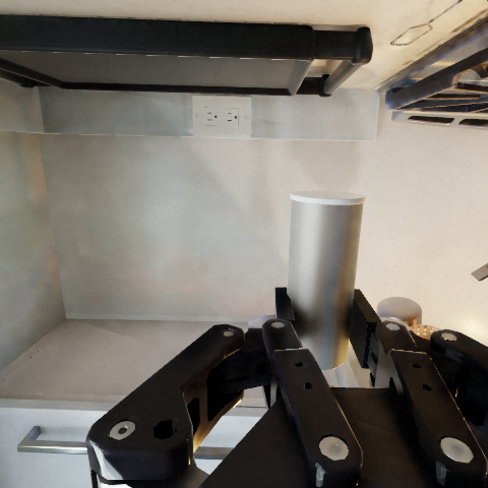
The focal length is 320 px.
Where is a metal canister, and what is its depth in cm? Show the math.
Pixel: (330, 282)
Edge pixels: (287, 278), (354, 281)
Span in pixels = sqrt((354 - 287)^2 + (281 - 278)^2) = 67 px
Real span: about 3.0 cm
Depth = focal length * real span / span in pixels = 320 * 3.0 / 67 = 14.3 cm
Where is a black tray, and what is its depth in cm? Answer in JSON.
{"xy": [228, 64], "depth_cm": 39.6}
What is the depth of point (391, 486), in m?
0.06
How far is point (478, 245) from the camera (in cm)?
74.1
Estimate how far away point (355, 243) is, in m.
0.14
